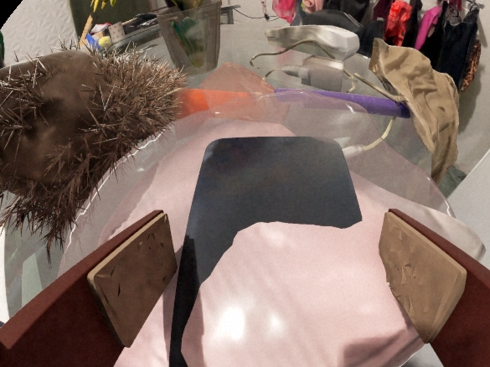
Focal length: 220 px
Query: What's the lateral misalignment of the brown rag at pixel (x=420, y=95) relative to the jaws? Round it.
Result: 0.14 meters to the right.
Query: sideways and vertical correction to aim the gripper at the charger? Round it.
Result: 0.05 meters to the right, 0.11 meters up.
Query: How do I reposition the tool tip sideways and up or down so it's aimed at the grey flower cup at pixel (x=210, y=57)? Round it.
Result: 0.08 meters to the left, 0.14 meters up.
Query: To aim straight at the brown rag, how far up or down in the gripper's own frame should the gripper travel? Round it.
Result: 0.09 meters up.
